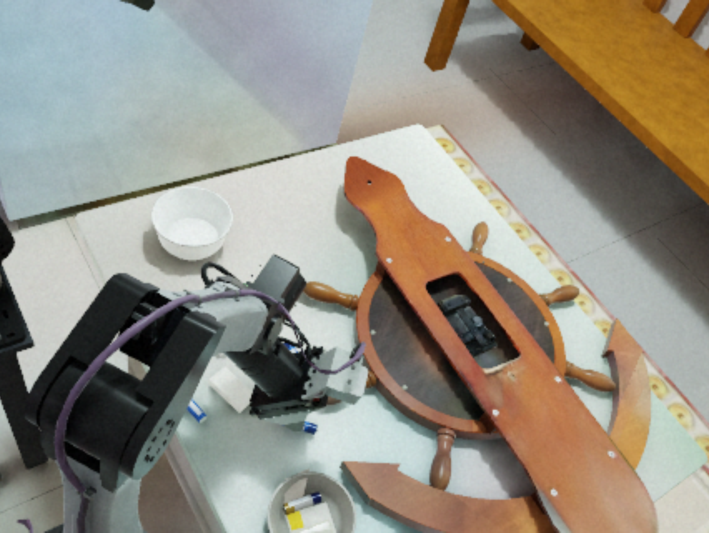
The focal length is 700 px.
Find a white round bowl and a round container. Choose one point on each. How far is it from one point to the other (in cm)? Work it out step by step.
White round bowl: at (183, 222), depth ~ 112.5 cm
Round container: at (337, 495), depth ~ 89.2 cm
Gap in the image plane ~ 44.6 cm
Depth gap = 112.5 - 89.2 = 23.3 cm
Total distance = sqrt(gap in the image plane**2 + depth gap**2) = sqrt(44.6**2 + 23.3**2) = 50.3 cm
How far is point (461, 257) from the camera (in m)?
1.136
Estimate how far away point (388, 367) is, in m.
1.015
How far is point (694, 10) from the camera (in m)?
2.183
